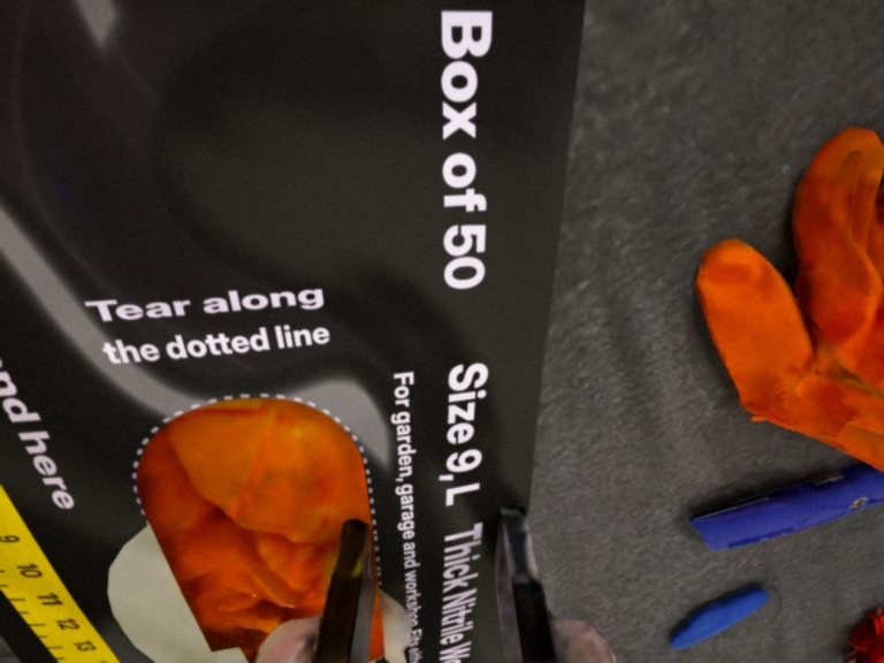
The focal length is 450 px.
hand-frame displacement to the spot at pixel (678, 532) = Right by 12 cm, down by 10 cm, forward by 7 cm
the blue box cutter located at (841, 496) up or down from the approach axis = Down
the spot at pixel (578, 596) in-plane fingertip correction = Right by 8 cm, down by 15 cm
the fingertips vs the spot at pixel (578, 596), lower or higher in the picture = Higher
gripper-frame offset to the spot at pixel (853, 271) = Right by 13 cm, up by 5 cm, forward by 5 cm
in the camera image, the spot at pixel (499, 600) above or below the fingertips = Below
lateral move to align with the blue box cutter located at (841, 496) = Right by 19 cm
